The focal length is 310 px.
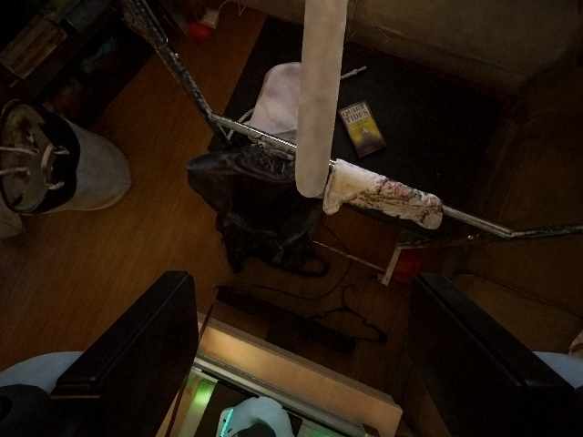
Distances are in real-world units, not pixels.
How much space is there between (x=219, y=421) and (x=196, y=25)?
1.699 meters

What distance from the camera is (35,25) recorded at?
1.269 meters

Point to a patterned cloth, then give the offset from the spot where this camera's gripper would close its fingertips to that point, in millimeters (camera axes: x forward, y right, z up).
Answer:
[392, 201], offset (631, 229, 61)

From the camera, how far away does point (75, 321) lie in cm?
149.6

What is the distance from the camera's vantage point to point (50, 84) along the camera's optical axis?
136.4 cm

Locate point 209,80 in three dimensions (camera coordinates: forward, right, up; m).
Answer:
(1.609, -0.428, 0.717)

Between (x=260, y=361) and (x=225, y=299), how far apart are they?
2.262 feet

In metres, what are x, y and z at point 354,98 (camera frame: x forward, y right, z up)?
(1.102, 0.225, 0.426)

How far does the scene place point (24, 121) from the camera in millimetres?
1277

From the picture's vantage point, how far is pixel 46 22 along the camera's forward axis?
1.294 metres

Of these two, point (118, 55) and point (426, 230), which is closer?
point (426, 230)

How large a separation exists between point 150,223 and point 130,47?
0.919 m

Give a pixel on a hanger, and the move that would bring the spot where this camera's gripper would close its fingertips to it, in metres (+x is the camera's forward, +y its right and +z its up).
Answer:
[384,338], offset (1.359, 0.432, -0.535)

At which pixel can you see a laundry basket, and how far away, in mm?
[41, 155], 1411 mm

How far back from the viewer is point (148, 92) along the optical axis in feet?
5.291

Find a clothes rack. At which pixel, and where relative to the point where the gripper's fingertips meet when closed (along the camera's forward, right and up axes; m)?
(166, 55), offset (0.384, -0.190, 0.267)

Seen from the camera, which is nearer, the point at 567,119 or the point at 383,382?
the point at 567,119

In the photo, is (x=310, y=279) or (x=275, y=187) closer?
(x=275, y=187)

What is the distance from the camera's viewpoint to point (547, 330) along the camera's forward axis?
1.012m

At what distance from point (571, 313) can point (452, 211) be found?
2.559 ft

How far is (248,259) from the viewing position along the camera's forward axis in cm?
149.0
